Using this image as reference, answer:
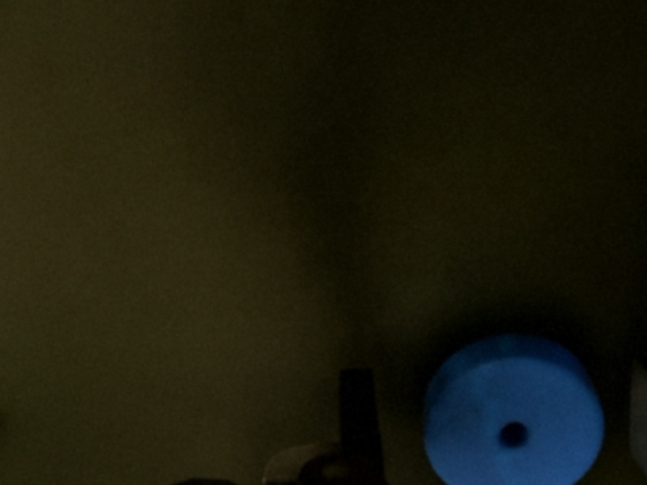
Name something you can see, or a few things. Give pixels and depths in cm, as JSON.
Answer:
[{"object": "blue disc", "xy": [530, 398], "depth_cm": 16.1}]

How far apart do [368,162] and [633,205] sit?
0.052m

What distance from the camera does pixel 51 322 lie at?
0.170 m

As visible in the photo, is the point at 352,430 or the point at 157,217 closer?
the point at 352,430

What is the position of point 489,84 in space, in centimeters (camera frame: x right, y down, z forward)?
(3.0, -2.9, 14.7)

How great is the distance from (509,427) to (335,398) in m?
0.037

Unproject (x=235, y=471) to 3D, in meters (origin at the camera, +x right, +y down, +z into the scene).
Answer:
(-0.019, 0.051, 0.186)

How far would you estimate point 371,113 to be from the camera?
0.491 feet

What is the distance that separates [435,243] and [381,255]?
1.1 cm

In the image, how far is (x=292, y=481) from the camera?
128 millimetres

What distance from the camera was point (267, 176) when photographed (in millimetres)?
155

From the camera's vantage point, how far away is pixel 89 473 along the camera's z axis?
0.187 meters

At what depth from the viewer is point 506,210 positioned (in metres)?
0.157

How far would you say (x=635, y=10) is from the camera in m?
0.140

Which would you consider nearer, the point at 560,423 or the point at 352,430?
the point at 352,430

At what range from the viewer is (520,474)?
168 mm

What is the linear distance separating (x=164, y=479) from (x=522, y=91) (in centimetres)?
11.5

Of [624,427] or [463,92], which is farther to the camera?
[624,427]
